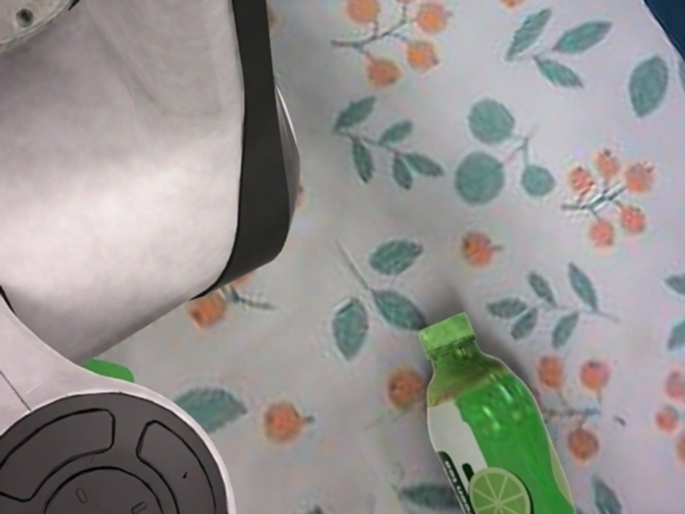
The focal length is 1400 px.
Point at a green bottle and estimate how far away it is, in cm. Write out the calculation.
Pixel: (476, 407)
Edge pixels: (439, 460), (543, 420)
Span in the image = sqrt((543 - 439)**2 + (460 - 420)**2) = 111 px
Real span ~ 6.2 cm
Distance from the camera = focal length * real span / span in the image = 1400 * 6.2 / 111 = 78.2 cm
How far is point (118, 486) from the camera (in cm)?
34.8
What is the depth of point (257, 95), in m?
0.392
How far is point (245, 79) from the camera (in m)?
0.379
